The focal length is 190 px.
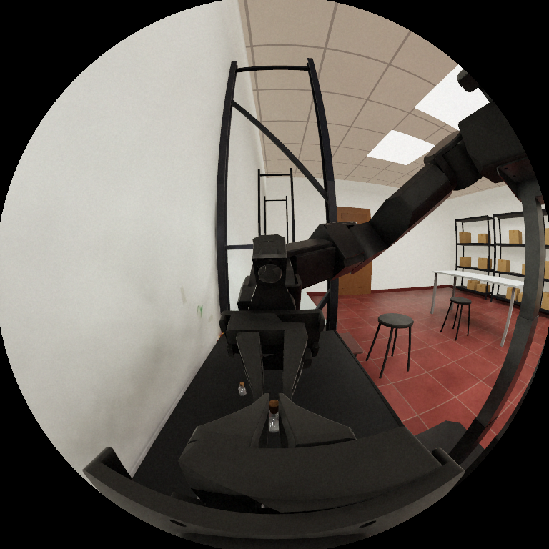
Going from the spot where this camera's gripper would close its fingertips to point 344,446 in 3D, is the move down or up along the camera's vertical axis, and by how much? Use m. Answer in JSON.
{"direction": "up", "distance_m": 0.037}

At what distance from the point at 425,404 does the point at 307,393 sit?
1255mm

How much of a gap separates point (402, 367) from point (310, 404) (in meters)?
1.586

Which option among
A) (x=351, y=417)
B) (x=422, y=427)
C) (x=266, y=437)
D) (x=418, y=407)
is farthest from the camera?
(x=418, y=407)

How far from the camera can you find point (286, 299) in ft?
0.582

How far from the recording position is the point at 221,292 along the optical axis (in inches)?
25.19

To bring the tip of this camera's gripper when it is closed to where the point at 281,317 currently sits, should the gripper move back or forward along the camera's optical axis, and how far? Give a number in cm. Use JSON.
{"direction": "forward", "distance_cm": 7.0}

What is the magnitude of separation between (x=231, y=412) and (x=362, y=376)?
286 mm

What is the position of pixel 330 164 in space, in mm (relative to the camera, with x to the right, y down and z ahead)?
(197, -385, 580)

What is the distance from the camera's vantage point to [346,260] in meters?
0.356

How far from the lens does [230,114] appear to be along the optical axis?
594 millimetres

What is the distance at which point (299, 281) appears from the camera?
0.241 m

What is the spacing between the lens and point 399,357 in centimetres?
148.3

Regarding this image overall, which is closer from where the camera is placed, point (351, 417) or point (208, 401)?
point (351, 417)

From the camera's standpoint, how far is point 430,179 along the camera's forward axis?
0.278 metres

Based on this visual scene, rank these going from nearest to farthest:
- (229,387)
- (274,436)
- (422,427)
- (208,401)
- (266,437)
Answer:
(266,437) → (274,436) → (208,401) → (229,387) → (422,427)

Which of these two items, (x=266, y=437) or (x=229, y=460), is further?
(x=266, y=437)

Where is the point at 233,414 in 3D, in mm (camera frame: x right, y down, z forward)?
(-17, 57, 63)

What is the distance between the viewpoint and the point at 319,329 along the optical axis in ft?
0.592

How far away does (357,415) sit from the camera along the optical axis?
0.246m

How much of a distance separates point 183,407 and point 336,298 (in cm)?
55.0

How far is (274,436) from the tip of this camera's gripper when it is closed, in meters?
0.197

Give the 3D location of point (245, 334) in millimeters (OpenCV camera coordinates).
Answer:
(-24, 51, 155)

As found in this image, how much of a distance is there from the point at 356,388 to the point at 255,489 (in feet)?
1.272

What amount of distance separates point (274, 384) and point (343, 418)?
0.532 ft

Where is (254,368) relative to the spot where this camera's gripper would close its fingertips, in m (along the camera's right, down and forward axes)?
(-0.016, -0.012, 0.027)

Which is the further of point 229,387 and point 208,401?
point 229,387
